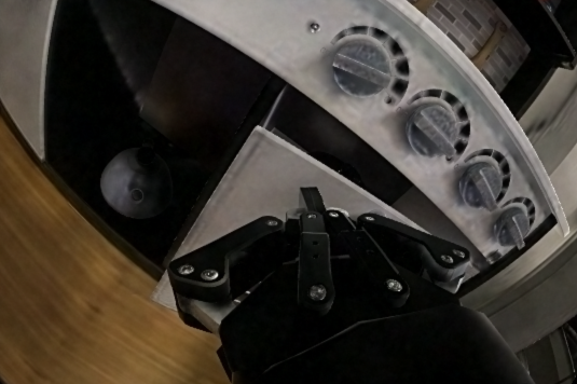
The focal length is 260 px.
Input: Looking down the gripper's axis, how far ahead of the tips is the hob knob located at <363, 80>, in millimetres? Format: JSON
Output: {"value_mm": 15}
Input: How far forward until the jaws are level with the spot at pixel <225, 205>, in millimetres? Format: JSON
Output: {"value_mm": 14}
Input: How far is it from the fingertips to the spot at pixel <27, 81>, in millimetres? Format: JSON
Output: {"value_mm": 449}
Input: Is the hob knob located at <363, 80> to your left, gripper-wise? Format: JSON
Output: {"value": false}
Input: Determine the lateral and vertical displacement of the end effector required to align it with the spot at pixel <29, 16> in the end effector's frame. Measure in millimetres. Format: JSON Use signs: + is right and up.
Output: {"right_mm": -366, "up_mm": 213}
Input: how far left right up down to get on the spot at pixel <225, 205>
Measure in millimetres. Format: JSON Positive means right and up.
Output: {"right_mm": -55, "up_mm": -10}
